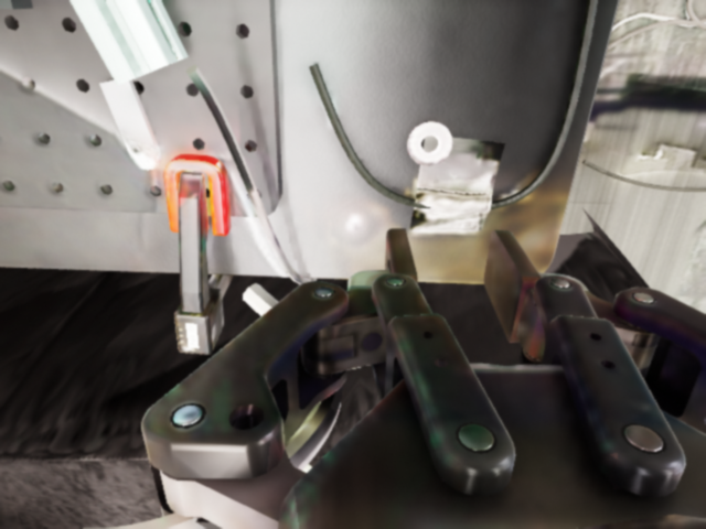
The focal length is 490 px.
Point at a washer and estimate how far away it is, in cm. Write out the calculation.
Pixel: (415, 151)
Opposite edges: (407, 143), (452, 143)
Size in the image = 452 - 407 = 45 px
True size ≈ 2.2 cm
Depth = focal length × true size / size in the image = 490 × 2.2 / 45 = 24.0 cm
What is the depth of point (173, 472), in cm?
8.2
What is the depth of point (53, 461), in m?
0.32
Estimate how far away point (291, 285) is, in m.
0.49
